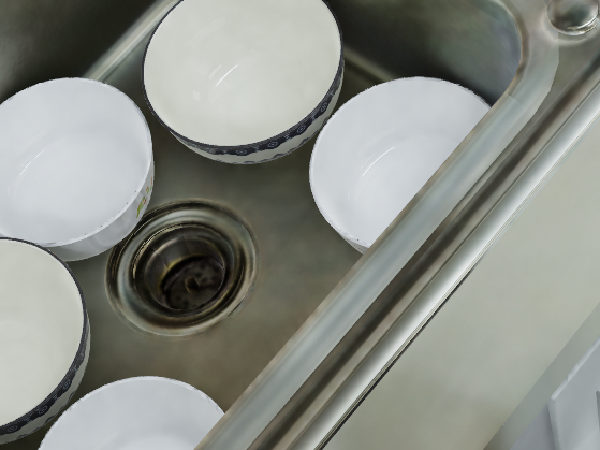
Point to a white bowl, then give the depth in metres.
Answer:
(52, 164), 1.289 metres

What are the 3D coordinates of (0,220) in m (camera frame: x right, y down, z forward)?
(-0.226, -0.003, 1.253)

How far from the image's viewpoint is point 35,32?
4.098 feet

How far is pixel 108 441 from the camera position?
1.15 metres

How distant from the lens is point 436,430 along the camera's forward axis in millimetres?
922

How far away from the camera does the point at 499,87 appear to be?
115.0 centimetres

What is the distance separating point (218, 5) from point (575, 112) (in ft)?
1.22

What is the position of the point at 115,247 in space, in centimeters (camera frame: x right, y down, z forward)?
(-13.9, 1.7, 125.4)

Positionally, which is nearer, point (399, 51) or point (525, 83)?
point (525, 83)

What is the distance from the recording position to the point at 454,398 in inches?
36.57

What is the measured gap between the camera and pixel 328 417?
3.066ft

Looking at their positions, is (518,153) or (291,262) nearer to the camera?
(518,153)

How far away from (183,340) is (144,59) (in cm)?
21.2

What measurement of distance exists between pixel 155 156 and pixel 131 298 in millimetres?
120

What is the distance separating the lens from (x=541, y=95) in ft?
3.35

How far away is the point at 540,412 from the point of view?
3.432 feet

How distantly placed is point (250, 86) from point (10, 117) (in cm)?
18.6

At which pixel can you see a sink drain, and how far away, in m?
(191, 269), 1.271 m
